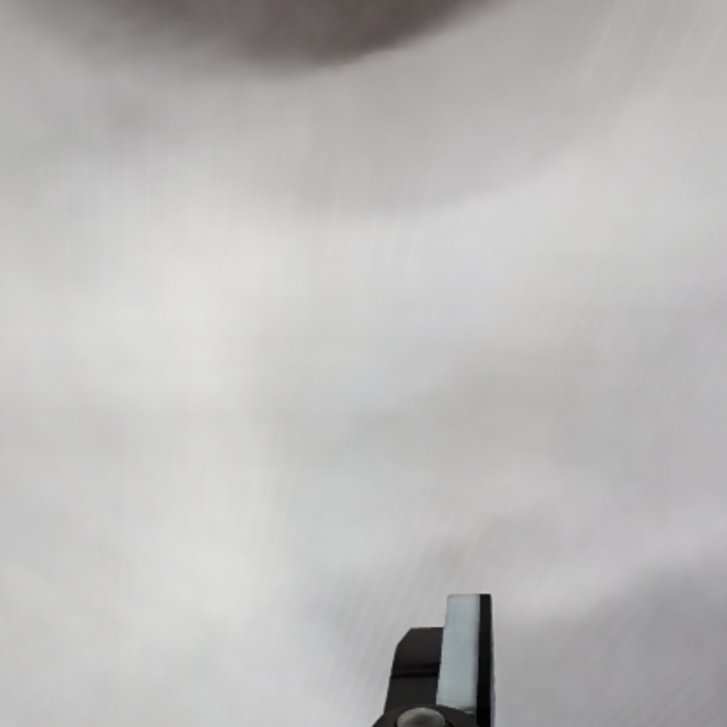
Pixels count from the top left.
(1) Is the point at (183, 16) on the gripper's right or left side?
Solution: left
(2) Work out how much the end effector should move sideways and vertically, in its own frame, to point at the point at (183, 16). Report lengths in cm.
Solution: left by 10.1 centimeters, then up by 9.8 centimeters
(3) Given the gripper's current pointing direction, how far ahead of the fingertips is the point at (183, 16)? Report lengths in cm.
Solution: 10.0 centimeters
